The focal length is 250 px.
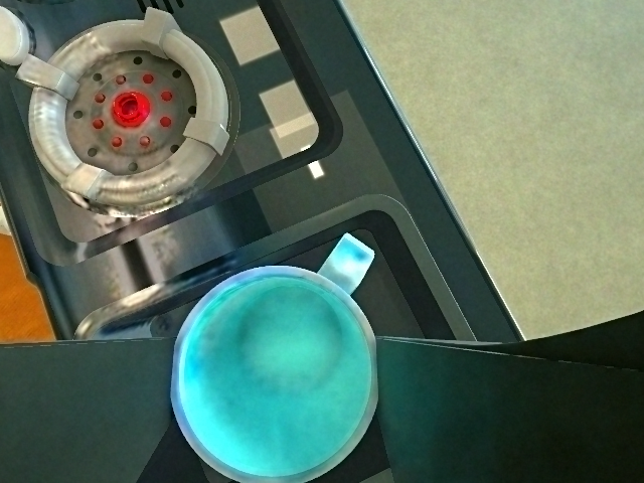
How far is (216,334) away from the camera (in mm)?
92

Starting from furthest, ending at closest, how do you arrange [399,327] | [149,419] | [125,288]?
[399,327] > [125,288] > [149,419]

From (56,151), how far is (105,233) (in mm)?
37

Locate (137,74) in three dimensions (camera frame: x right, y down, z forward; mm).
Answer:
(-82, -74, 112)

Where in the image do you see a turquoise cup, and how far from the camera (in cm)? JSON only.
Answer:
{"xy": [254, 395], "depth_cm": 9.9}

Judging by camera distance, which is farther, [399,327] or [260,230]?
[399,327]

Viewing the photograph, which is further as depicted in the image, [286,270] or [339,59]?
[339,59]

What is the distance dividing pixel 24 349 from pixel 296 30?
0.462 ft

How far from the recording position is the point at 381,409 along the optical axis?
0.227 ft

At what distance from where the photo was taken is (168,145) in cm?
10.9

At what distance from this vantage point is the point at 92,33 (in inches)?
4.27

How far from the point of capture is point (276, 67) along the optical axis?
116mm

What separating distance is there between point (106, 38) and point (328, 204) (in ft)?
0.39

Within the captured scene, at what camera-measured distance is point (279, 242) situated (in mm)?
102

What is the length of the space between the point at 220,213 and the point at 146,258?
3.5cm

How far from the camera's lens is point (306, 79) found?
0.11m

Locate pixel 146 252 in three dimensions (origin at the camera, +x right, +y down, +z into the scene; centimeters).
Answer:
(-7.2, 0.4, 10.3)

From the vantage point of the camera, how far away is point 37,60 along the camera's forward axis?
104 mm
